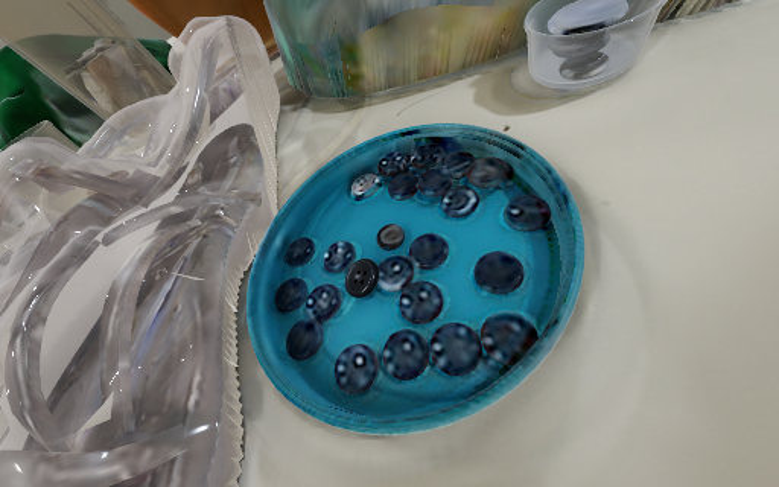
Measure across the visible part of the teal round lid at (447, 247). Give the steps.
True size ≈ 9.7 cm
Edge pixels: (292, 403), (540, 155)
Size in the image = √((540 − 292)² + (403 − 155)²) = 351 px
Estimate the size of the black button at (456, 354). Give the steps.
True size ≈ 1.3 cm
Edge pixels: (456, 322), (456, 375)
Size in the image = 375 − 322 = 53 px
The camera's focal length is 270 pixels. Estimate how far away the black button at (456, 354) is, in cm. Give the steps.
Depth = focal length × true size / size in the image = 270 × 1.3 / 53 = 6.6 cm
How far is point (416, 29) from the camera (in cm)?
13.2
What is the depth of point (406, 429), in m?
0.054
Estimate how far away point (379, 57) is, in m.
0.146
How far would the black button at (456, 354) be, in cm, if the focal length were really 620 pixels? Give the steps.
Depth = focal length × true size / size in the image = 620 × 1.3 / 53 = 15.2 cm
